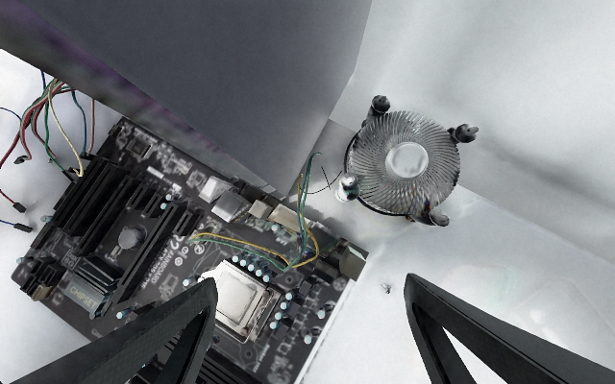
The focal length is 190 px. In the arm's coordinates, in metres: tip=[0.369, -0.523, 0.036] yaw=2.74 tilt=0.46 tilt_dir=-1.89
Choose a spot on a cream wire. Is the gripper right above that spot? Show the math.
Cream wire: pixel (51, 88)
Where the gripper would land: (312, 258)
Error right in the image ≈ -0.201 m
Error up in the image ≈ 0.138 m
Image right, in the arm's axes = (cos(yaw), sin(yaw)) = (cos(2.74), sin(2.74)) = (-0.920, 0.391)
Image up, in the arm's axes = (-sin(yaw), cos(yaw)) = (-0.391, -0.920)
Move = error right * image right + error up * image up = -0.201 * (-0.920, 0.391) + 0.138 * (-0.391, -0.920) = (0.131, -0.206) m
Target = tip + move = (0.369, -0.523) + (0.131, -0.206) = (0.500, -0.729) m
Length of the move = sqrt(0.131^2 + (-0.206)^2) = 0.244 m
Lined up (within 0.02 m)? 0.244 >= 0.02, so no
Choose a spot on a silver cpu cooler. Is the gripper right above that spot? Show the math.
Silver cpu cooler: pixel (409, 194)
Where the gripper would land: (312, 258)
Error right in the image ≈ 0.082 m
Error up in the image ≈ 0.050 m
Image right, in the arm's axes = (cos(yaw), sin(yaw)) = (cos(2.74), sin(2.74)) = (-0.920, 0.391)
Image up, in the arm's axes = (-sin(yaw), cos(yaw)) = (-0.391, -0.920)
Move = error right * image right + error up * image up = 0.082 * (-0.920, 0.391) + 0.050 * (-0.391, -0.920) = (-0.095, -0.014) m
Target = tip + move = (0.369, -0.523) + (-0.095, -0.014) = (0.274, -0.537) m
Length of the move = sqrt((-0.095)^2 + (-0.014)^2) = 0.096 m
Lined up (within 0.02 m)? 0.096 >= 0.02, so no
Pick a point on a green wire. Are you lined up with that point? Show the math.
Green wire: pixel (63, 171)
Where the gripper would land: (312, 258)
Error right in the image ≈ -0.268 m
Error up in the image ≈ 0.088 m
Image right, in the arm's axes = (cos(yaw), sin(yaw)) = (cos(2.74), sin(2.74)) = (-0.920, 0.391)
Image up, in the arm's axes = (-sin(yaw), cos(yaw)) = (-0.391, -0.920)
Move = error right * image right + error up * image up = -0.268 * (-0.920, 0.391) + 0.088 * (-0.391, -0.920) = (0.212, -0.186) m
Target = tip + move = (0.369, -0.523) + (0.212, -0.186) = (0.581, -0.709) m
Length of the move = sqrt(0.212^2 + (-0.186)^2) = 0.282 m
Lined up (within 0.02 m)? 0.282 >= 0.02, so no
